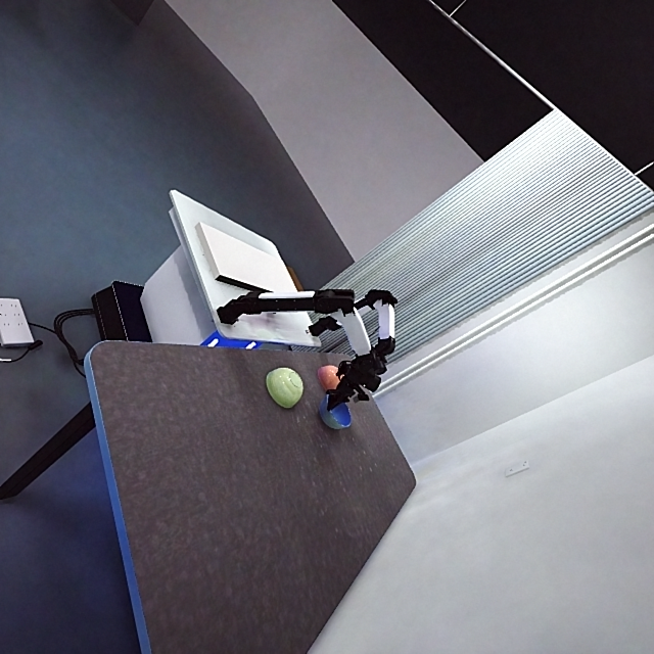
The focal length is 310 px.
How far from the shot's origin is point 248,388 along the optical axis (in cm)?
98.7

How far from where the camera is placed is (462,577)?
0.645m

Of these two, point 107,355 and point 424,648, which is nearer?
point 424,648

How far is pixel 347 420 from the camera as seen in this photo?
4.107 ft

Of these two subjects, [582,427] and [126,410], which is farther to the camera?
[582,427]

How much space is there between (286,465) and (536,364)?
179.3 centimetres

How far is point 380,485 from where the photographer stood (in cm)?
128.5

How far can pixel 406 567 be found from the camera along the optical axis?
81.1cm

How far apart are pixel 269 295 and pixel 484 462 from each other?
1187 millimetres

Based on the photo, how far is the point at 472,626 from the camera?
50.4 centimetres

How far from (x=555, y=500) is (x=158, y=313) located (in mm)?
1614

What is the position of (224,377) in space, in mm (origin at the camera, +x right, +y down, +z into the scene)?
(-308, 152, 930)

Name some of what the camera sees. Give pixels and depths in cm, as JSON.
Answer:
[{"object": "green bowl", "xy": [279, 389], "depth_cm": 104.7}, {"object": "blue bowl", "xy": [341, 416], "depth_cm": 128.0}]

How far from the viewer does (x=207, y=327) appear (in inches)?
51.40

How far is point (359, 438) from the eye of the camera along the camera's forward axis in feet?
4.488

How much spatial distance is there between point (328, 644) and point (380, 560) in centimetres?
31.9

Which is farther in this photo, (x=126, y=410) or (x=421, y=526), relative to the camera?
(x=421, y=526)

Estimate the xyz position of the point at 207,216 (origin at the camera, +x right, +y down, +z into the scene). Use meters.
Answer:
(-0.537, -0.500, 1.398)
